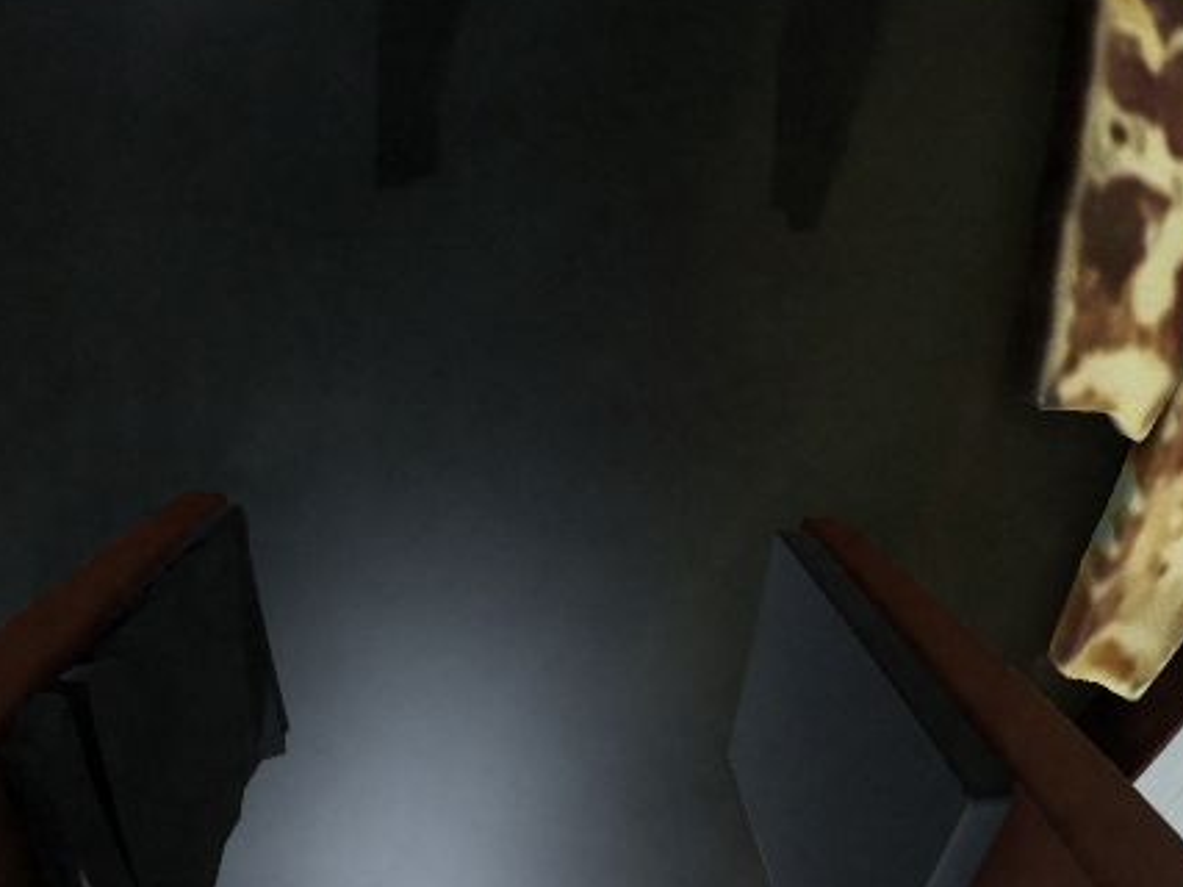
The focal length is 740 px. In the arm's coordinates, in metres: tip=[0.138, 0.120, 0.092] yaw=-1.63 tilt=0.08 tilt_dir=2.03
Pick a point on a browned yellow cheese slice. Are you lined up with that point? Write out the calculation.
Browned yellow cheese slice: pixel (1148, 126)
Spot straight below the gripper: (538, 470)
Gap right in the image ~ 0.092 m
Gap up in the image ~ 0.069 m
Image right, in the arm's axes = (cos(yaw), sin(yaw)) = (cos(-1.63), sin(-1.63)) = (-0.059, -0.998)
Image up, in the arm's axes = (-sin(yaw), cos(yaw)) = (0.998, -0.059)
Move = gap right * image right + gap up * image up = 0.092 * (-0.059, -0.998) + 0.069 * (0.998, -0.059) = (0.063, -0.096) m
Goal = tip + move = (0.138, 0.120) + (0.063, -0.096) = (0.201, 0.024) m
Length of the move = sqrt(0.063**2 + (-0.096)**2) = 0.115 m
Lined up (within 0.02 m)? 0.115 >= 0.02, so no
